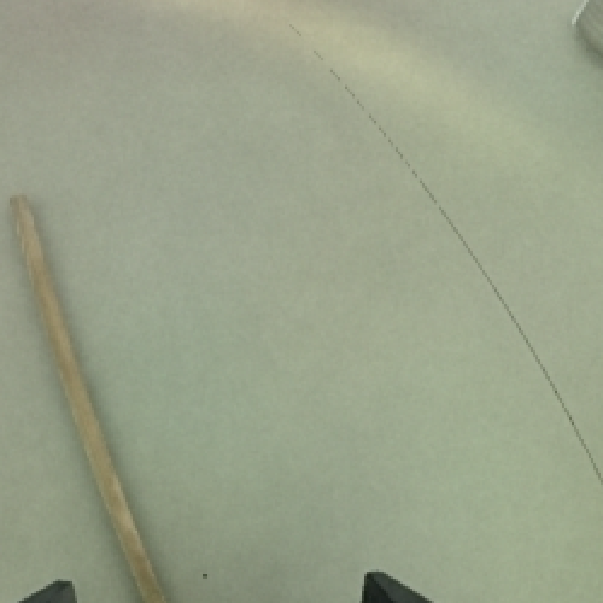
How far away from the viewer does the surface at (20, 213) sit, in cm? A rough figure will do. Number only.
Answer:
23
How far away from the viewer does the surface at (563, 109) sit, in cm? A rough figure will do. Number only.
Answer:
37
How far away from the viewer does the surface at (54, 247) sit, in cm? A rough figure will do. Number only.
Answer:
23
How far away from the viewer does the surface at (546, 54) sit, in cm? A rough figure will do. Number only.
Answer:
41
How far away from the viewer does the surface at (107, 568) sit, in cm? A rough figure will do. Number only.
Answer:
17
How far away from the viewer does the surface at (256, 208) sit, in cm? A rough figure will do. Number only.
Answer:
26
